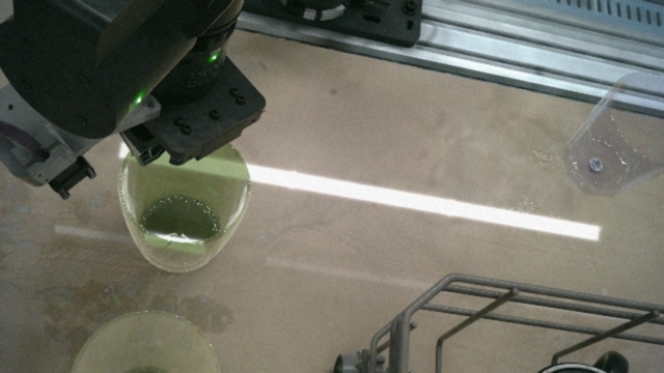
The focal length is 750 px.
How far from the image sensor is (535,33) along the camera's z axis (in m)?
0.713

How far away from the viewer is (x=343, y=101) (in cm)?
63.2

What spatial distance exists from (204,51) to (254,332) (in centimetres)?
24.0

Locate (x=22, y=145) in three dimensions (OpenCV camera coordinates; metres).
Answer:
(-0.138, -0.018, 0.336)

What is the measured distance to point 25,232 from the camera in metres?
0.528

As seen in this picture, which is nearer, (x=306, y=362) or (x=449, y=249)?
(x=306, y=362)

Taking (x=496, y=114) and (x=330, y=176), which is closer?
(x=330, y=176)

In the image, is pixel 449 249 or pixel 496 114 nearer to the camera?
pixel 449 249

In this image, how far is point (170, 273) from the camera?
21.28 inches

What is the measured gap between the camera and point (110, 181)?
0.557 metres

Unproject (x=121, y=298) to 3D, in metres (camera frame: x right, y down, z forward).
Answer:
(-0.146, 0.078, 0.525)

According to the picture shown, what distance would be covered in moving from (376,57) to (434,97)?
70 mm

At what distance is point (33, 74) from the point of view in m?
0.293

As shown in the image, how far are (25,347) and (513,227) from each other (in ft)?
1.246

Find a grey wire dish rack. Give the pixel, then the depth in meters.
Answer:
[402, 333], 0.399 meters

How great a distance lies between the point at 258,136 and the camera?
60.0cm

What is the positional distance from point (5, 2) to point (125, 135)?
0.255 m

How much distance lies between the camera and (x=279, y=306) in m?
0.550

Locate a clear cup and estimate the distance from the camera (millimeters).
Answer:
(632,115), 643 millimeters
